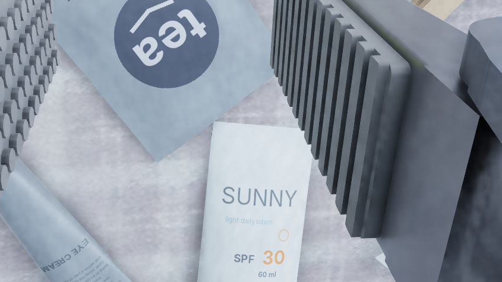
In the photo, the spot at pixel <201, 27> is found to the right of the gripper.
Along the gripper's own axes, the grey tea sachet at <188, 27> is offset from the fingertips by 0.9cm to the right, 3.5cm down and 9.3cm forward.
Relative to where the gripper currently aims, the spot at pixel <219, 234> lies 1.9cm to the right and 11.4cm down.
The distance separating the spot at pixel <452, 5> from the fingertips is 15.2cm.
Along where the gripper points, the separation between its tips and the spot at pixel <201, 27> is 9.4cm.
